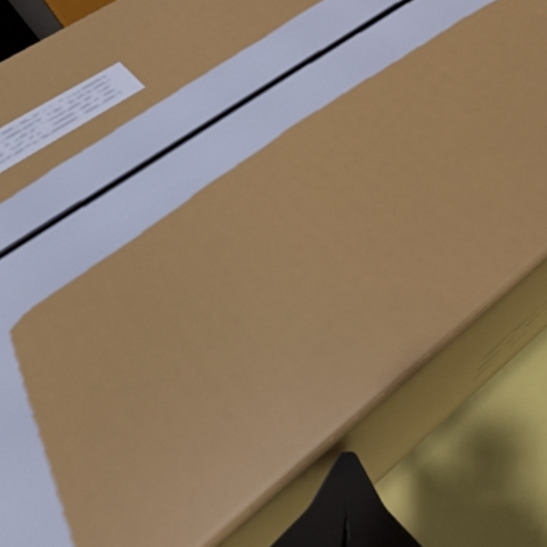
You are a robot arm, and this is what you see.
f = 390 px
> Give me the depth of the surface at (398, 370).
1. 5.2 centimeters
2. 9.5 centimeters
2. 9.5 centimeters
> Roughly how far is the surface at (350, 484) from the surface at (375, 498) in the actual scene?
0.8 centimeters
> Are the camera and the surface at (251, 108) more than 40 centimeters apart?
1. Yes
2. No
2. No
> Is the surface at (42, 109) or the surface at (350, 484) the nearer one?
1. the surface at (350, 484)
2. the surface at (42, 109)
1. the surface at (350, 484)
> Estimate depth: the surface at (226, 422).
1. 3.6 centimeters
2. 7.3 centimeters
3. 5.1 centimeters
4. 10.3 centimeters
4. 10.3 centimeters
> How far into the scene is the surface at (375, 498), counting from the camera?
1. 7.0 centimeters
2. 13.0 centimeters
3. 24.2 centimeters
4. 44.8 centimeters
1. 7.0 centimeters
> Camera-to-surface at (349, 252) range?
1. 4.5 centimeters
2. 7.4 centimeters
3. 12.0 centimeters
3. 12.0 centimeters
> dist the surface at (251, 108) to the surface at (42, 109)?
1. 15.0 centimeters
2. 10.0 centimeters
2. 10.0 centimeters
